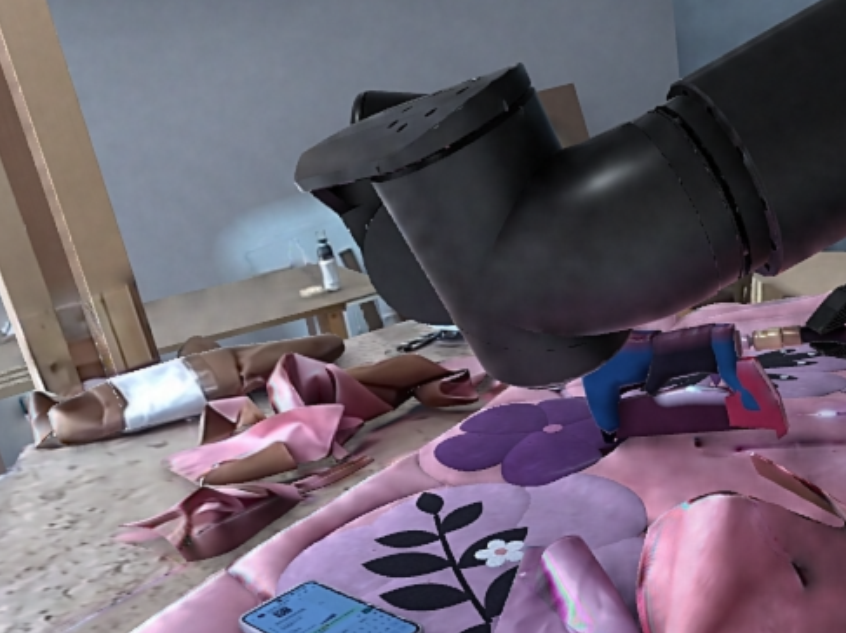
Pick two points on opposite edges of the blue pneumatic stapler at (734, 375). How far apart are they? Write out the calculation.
Actual size ≈ 10.6 cm
Opposite edges: (734, 327), (736, 429)
Apparent size = √((736 - 734)² + (429 - 327)²) = 102 px
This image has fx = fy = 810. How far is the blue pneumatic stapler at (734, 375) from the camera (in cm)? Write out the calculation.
Depth = focal length · actual size / apparent size = 810 · 10.6 / 102 = 84.2 cm
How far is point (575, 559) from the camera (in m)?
0.63
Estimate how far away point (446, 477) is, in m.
0.91
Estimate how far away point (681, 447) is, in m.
0.87
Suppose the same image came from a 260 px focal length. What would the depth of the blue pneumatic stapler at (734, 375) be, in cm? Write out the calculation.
Depth = focal length · actual size / apparent size = 260 · 10.6 / 102 = 27.0 cm
